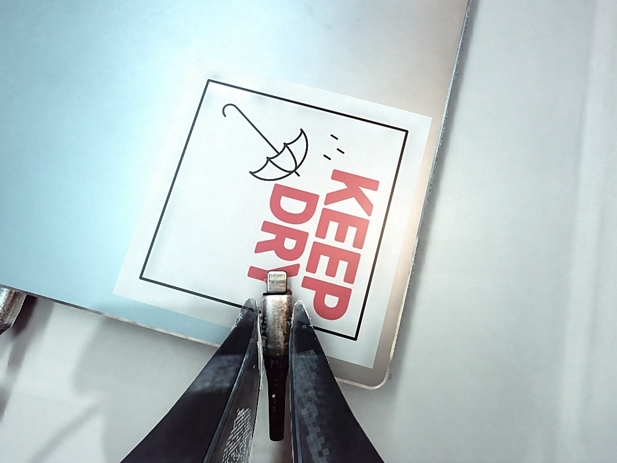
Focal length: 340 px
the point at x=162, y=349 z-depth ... 133 millimeters.
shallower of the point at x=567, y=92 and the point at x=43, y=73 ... The point at x=43, y=73.
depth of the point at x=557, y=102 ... 147 millimeters.
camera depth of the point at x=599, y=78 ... 148 millimeters.
